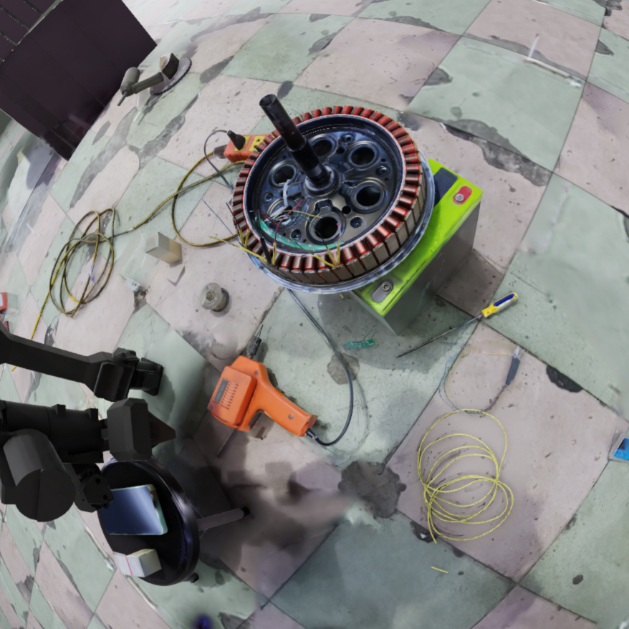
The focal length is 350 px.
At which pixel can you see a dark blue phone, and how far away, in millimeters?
(130, 507), 455 millimeters

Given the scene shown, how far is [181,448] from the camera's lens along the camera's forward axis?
599 mm

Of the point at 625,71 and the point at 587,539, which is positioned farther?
the point at 625,71

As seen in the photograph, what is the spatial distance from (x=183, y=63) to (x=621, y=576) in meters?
1.67

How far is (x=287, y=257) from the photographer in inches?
12.98

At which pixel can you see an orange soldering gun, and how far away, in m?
(242,395), 0.500 m

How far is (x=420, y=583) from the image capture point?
0.41 meters

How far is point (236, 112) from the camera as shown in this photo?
0.74m

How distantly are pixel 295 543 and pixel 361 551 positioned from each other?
111mm

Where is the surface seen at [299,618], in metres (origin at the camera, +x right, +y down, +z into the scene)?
(-0.029, 0.535, 0.453)

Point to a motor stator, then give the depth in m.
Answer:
(355, 203), 0.335 m

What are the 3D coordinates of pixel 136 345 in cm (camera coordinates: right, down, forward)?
(-38.4, 6.6, 68.7)

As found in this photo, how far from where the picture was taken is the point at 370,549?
0.45m

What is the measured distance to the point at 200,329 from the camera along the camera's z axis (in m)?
0.63

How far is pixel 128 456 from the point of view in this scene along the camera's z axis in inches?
11.05

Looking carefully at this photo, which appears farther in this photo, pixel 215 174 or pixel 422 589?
pixel 215 174

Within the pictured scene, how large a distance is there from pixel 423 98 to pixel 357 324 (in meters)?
0.47

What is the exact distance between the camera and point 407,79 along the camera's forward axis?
600 mm

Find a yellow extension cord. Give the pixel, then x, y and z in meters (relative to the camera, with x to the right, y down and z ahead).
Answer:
(194,166), at (-0.280, -0.344, 0.733)

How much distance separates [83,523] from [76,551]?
0.429ft
